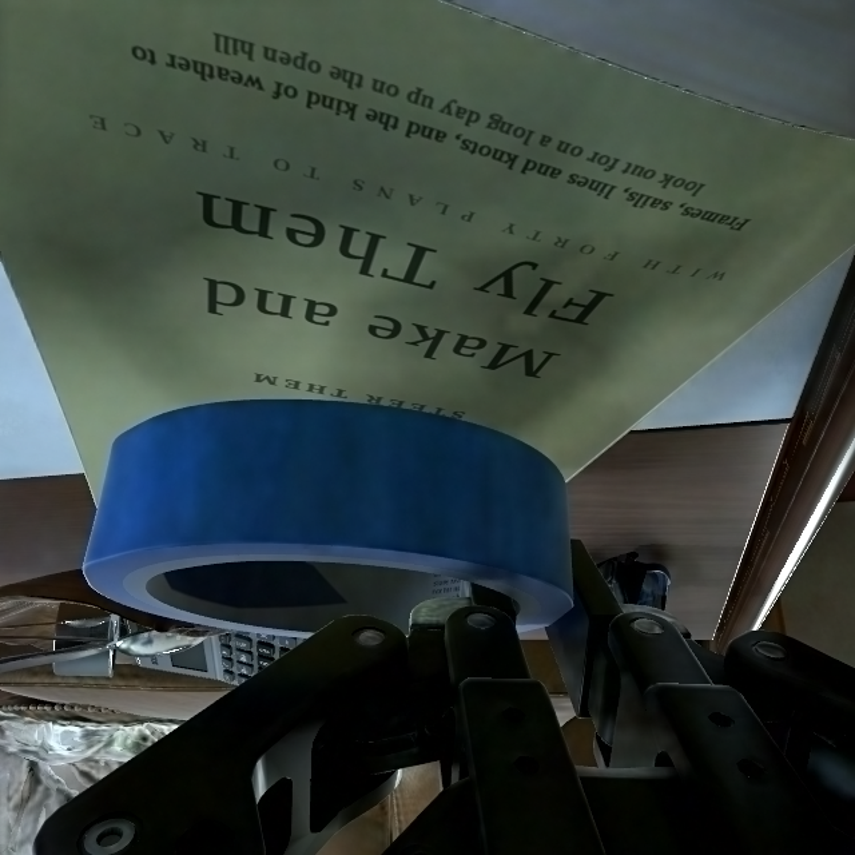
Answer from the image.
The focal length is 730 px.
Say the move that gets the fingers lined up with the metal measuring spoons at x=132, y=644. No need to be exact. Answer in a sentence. You point straight at the metal measuring spoons at x=132, y=644 after moving 18 cm left and 15 cm down.
